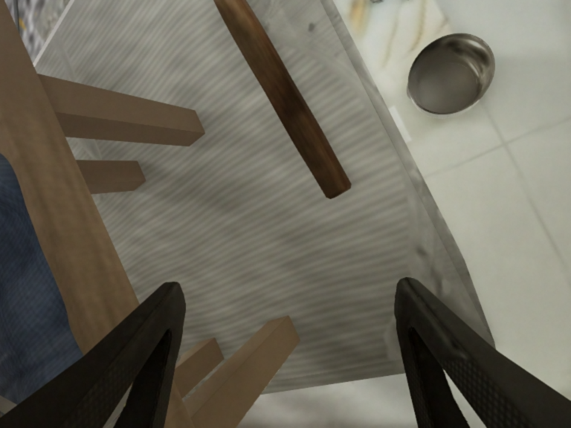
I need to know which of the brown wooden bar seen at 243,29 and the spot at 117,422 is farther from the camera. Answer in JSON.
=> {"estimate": "brown wooden bar seen at 243,29"}
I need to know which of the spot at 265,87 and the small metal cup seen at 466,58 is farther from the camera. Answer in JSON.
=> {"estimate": "spot at 265,87"}
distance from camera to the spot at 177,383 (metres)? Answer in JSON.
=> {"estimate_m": 0.400}
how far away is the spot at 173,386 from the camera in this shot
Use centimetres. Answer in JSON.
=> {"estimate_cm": 19.8}
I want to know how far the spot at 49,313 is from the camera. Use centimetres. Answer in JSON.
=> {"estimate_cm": 17.7}
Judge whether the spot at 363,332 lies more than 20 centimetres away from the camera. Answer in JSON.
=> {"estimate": true}
